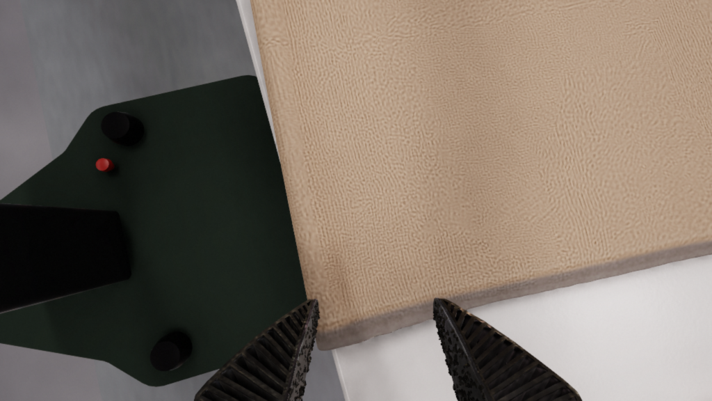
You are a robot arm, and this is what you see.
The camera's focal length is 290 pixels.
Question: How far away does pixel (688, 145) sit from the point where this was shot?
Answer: Approximately 19 cm.

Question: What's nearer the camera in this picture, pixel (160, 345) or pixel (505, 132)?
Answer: Pixel (505, 132).

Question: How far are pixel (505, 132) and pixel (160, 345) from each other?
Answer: Approximately 69 cm.

